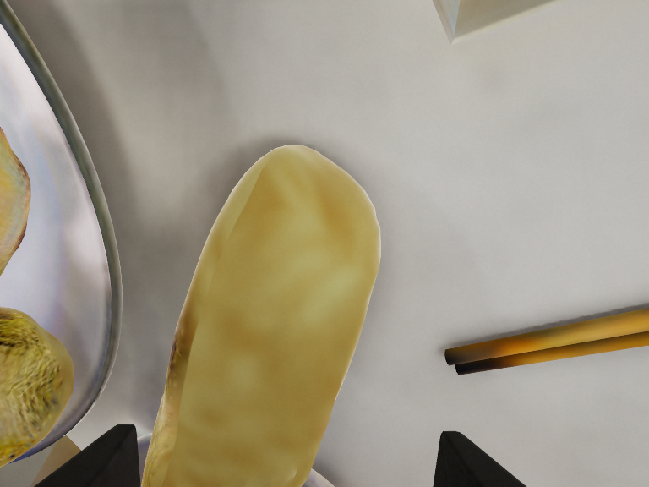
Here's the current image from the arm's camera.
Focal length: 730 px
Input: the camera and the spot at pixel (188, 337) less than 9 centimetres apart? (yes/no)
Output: No
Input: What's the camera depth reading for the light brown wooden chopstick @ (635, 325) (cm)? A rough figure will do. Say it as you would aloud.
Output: Fifteen centimetres
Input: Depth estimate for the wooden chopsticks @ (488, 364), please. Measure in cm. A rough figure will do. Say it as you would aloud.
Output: Seventeen centimetres
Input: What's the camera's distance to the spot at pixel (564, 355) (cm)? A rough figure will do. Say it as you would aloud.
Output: Sixteen centimetres
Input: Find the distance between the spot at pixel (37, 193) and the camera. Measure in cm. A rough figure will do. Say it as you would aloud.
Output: Fifteen centimetres
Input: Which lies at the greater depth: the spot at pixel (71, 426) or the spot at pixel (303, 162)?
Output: The spot at pixel (71, 426)
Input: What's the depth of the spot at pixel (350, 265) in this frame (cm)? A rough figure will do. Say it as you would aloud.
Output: Thirteen centimetres
